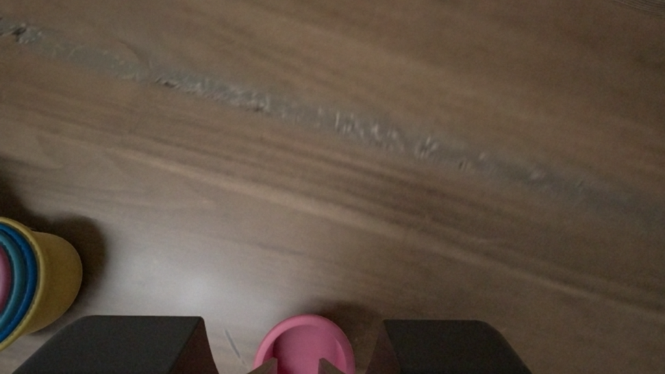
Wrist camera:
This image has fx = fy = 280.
Query: How much more must the gripper move forward for its fingers to be level with the light blue cup near 19,266?
Result: 4.6 cm
Query: How far apart are the jaw tips and the blue cup near 30,274?
Result: 16.8 cm
Query: how far do the fingers have to go forward to get to the spot at pixel 623,224
Result: 11.7 cm
Query: do i go right to grab the light blue cup near 19,266?
Result: no
